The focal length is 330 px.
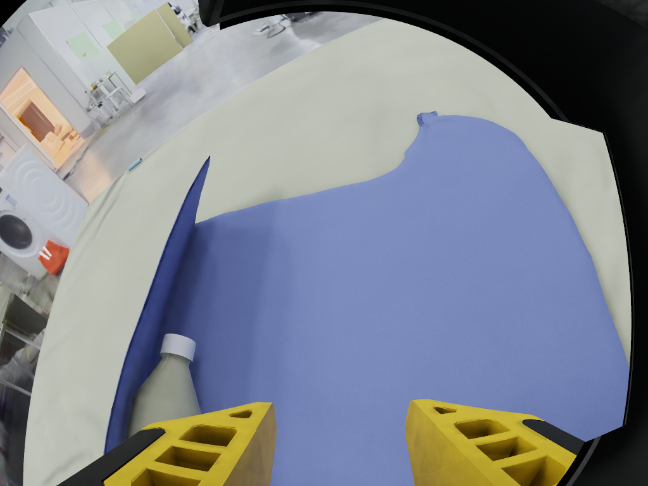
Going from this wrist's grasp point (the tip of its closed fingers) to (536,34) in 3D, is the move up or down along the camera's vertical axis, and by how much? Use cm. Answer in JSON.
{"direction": "up", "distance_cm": 6.4}

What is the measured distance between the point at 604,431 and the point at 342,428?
0.641 ft

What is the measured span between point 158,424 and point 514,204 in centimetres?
31.5

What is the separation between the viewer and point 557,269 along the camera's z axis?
22.2cm

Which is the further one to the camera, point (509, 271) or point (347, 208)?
point (347, 208)

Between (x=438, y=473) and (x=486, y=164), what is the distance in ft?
1.07

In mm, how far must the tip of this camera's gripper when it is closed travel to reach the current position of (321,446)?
169

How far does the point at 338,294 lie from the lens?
0.985 ft

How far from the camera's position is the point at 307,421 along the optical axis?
0.24 m

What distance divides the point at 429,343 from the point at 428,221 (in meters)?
0.12

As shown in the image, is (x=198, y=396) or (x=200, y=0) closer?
(x=200, y=0)

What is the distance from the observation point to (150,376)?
0.25m

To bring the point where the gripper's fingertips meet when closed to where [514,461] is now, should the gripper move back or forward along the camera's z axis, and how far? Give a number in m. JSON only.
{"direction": "back", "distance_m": 0.045}

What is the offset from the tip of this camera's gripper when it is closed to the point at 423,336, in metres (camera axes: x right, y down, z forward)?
(0.073, 0.021, 0.154)

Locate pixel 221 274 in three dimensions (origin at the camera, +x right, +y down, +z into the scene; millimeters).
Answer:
(-124, 39, 384)

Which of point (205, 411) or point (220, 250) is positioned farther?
point (220, 250)

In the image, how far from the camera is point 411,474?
18.3cm

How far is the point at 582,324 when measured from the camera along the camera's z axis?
0.19 metres

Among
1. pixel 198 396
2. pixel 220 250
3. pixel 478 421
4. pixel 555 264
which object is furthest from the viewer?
pixel 220 250

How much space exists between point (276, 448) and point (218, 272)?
225 mm

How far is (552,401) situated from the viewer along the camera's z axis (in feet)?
0.56

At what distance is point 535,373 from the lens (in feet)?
0.62

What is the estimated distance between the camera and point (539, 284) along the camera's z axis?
0.731 ft

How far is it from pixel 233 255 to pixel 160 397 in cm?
20.1

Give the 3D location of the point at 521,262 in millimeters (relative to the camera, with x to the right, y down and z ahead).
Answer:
(165, 17, 241)

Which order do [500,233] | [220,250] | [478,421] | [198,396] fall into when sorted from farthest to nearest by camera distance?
[220,250]
[198,396]
[500,233]
[478,421]

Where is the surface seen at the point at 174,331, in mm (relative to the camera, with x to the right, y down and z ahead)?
(-180, 107, 360)
